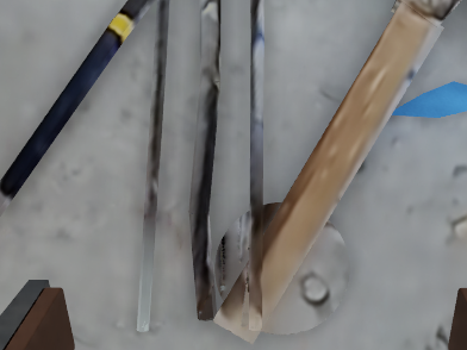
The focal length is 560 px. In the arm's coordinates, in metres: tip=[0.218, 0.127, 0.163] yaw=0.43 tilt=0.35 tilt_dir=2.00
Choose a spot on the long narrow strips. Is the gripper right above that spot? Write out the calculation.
Long narrow strips: at (253, 308)
Spot straight below the gripper: (271, 207)
Gap right in the picture ≈ -0.010 m
Gap up in the picture ≈ -0.047 m
Picture right, in the arm's axes = (cos(yaw), sin(yaw)) = (cos(0.43), sin(0.43)) = (0.909, 0.417)
Picture up, in the arm's axes = (-sin(yaw), cos(yaw)) = (-0.417, 0.909)
Move = gap right × picture right + gap up × picture up = -0.010 × (0.909, 0.417) + (-0.047) × (-0.417, 0.909) = (0.011, -0.047) m
Goal = tip + move = (0.218, 0.127) + (0.011, -0.047) = (0.229, 0.080) m
Length of the move = √(0.011² + (-0.047)²) = 0.048 m
Lined up (within 0.02 m)? 0.048 ≥ 0.02, so no
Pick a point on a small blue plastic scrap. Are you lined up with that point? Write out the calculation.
Small blue plastic scrap: at (461, 95)
Spot straight below the gripper: (271, 207)
Gap right in the picture ≈ 0.108 m
Gap up in the picture ≈ 0.063 m
Picture right, in the arm's axes = (cos(yaw), sin(yaw)) = (cos(0.43), sin(0.43)) = (0.909, 0.417)
Picture up, in the arm's axes = (-sin(yaw), cos(yaw)) = (-0.417, 0.909)
Move = gap right × picture right + gap up × picture up = 0.108 × (0.909, 0.417) + 0.063 × (-0.417, 0.909) = (0.072, 0.102) m
Goal = tip + move = (0.218, 0.127) + (0.072, 0.102) = (0.290, 0.229) m
Length of the move = √(0.072² + 0.102²) = 0.125 m
Lined up (within 0.02 m)? 0.125 ≥ 0.02, so no
